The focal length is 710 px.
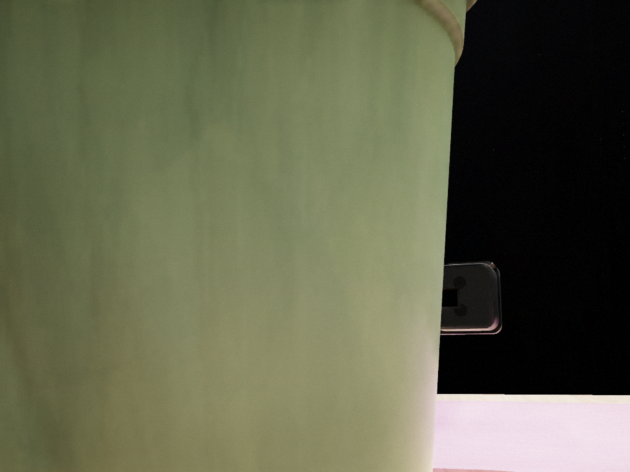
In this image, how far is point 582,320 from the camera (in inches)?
60.14

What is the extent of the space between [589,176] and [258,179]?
59.66 inches

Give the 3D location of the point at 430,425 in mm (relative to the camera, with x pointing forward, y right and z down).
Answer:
(207, 34, 55)

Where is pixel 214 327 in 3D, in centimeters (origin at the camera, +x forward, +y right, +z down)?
(15.4, -2.2, 2.0)

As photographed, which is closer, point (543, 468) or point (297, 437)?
point (297, 437)

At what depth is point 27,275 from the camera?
150 millimetres

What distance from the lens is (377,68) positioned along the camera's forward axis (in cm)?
17.6

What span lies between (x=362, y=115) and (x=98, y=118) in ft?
0.201

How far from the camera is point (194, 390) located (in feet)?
0.500

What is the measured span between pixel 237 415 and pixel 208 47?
80mm

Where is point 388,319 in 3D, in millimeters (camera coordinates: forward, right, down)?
(180, 18, 21)

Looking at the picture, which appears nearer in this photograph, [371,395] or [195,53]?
[195,53]

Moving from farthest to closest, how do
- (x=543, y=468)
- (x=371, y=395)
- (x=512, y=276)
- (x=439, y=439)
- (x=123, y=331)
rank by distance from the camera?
1. (x=512, y=276)
2. (x=439, y=439)
3. (x=543, y=468)
4. (x=371, y=395)
5. (x=123, y=331)

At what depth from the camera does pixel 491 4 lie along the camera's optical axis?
5.353ft

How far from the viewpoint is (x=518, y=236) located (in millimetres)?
1563

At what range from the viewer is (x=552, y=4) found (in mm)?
1613

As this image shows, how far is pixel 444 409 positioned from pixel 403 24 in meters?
0.386

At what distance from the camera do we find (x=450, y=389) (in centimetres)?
155.0

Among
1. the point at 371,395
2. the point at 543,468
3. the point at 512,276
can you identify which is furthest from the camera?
the point at 512,276

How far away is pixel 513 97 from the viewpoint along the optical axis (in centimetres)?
158.8

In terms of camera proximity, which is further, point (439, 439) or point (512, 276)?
point (512, 276)

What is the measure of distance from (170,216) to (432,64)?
8.9 centimetres

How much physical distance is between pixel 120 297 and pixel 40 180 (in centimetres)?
3.0
